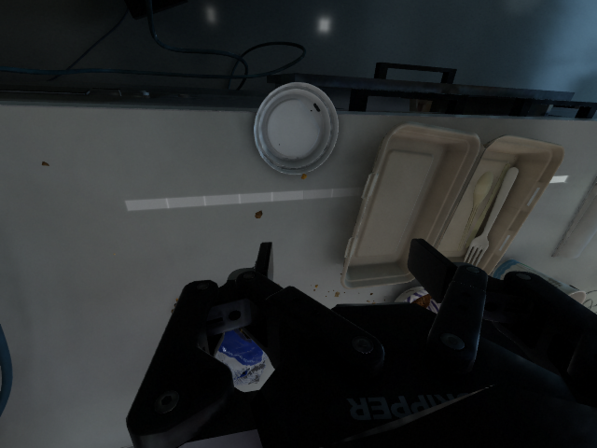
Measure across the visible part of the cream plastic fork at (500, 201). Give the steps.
Actual size: about 13.9 cm
Endpoints: (477, 248), (517, 169)
Size in the image = sqrt((517 - 477)^2 + (248 - 169)^2) = 89 px
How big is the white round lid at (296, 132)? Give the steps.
Actual size: about 9.3 cm
Endpoints: (296, 82), (296, 174)
Size in the image = 174 - 82 = 92 px
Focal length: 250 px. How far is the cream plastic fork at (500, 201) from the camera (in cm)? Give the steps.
Distance = focal length * actual size / size in the image = 250 * 13.9 / 89 = 39.0 cm
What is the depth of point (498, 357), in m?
0.074
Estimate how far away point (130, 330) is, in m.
0.355
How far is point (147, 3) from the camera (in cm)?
38.7
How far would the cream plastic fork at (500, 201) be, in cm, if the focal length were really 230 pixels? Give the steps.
Distance = focal length * actual size / size in the image = 230 * 13.9 / 89 = 35.9 cm
